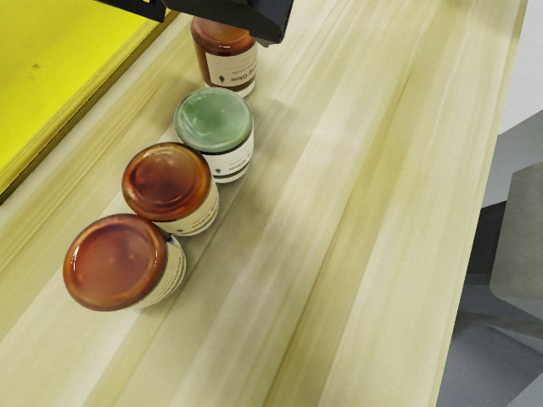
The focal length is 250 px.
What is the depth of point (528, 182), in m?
0.279
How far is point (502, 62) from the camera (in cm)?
32.8
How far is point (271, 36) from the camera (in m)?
0.139
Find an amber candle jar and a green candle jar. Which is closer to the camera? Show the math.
Amber candle jar: at (170, 197), depth ≈ 16.9 cm
Green candle jar: at (213, 125), depth ≈ 19.1 cm
Compare the depths: 16.9 < 19.1
Closer: amber candle jar
